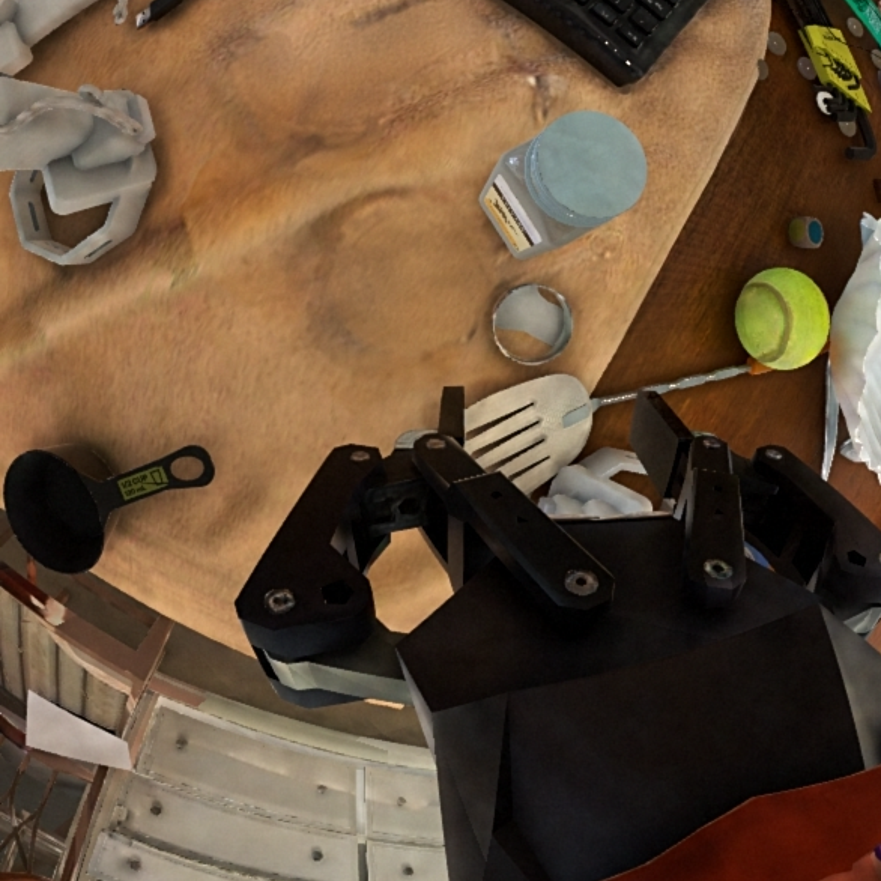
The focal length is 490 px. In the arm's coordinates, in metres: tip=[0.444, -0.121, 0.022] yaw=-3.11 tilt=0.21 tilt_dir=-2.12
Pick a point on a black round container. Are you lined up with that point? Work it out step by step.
Black round container: at (71, 531)
Going straight down, the gripper lands at: (494, 361)
Offset right in the picture ≈ -0.290 m
Offset up in the picture ≈ -0.105 m
Picture right, in the arm's axes = (cos(yaw), sin(yaw)) = (cos(-3.11), sin(-3.11)) = (-1.000, -0.032)
Picture up, in the arm's axes = (-sin(yaw), cos(yaw)) = (0.032, -1.000)
Move = offset right · picture right + offset up · picture up = -0.290 · (-1.000, -0.032) + (-0.105) · (0.032, -1.000) = (0.287, 0.114) m
Target = tip + move = (0.444, -0.121) + (0.287, 0.114) = (0.731, -0.007) m
Length of the move = √(0.287² + 0.114²) = 0.309 m
Lined up (within 0.02 m)? 0.309 ≥ 0.02, so no
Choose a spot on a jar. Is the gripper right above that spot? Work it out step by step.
Jar: at (537, 194)
Going straight down, the gripper lands at: (494, 361)
Offset right in the picture ≈ -0.005 m, after correcting for the viewing angle (in raw pixels, the point is right of the landing spot)
Offset up in the picture ≈ 0.074 m
Picture right, in the arm's axes = (cos(yaw), sin(yaw)) = (cos(-3.11), sin(-3.11)) = (-1.000, -0.032)
Picture up, in the arm's axes = (-sin(yaw), cos(yaw)) = (0.032, -1.000)
Move = offset right · picture right + offset up · picture up = -0.005 · (-1.000, -0.032) + 0.074 · (0.032, -1.000) = (0.007, -0.074) m
Target = tip + move = (0.444, -0.121) + (0.007, -0.074) = (0.451, -0.195) m
Length of the move = √(0.007² + (-0.074)²) = 0.074 m
Lined up (within 0.02 m)? 0.074 ≥ 0.02, so no
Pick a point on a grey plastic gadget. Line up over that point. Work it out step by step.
Grey plastic gadget: at (101, 137)
Going straight down, the gripper lands at: (494, 361)
Offset right in the picture ≈ -0.196 m
Offset up in the picture ≈ 0.123 m
Picture right, in the arm's axes = (cos(yaw), sin(yaw)) = (cos(-3.11), sin(-3.11)) = (-1.000, -0.032)
Picture up, in the arm's axes = (-sin(yaw), cos(yaw)) = (0.032, -1.000)
Move = offset right · picture right + offset up · picture up = -0.196 · (-1.000, -0.032) + 0.123 · (0.032, -1.000) = (0.200, -0.117) m
Target = tip + move = (0.444, -0.121) + (0.200, -0.117) = (0.644, -0.238) m
Length of the move = √(0.200² + (-0.117)²) = 0.232 m
Lined up already (within 0.02 m)? 0.232 ≥ 0.02, so no
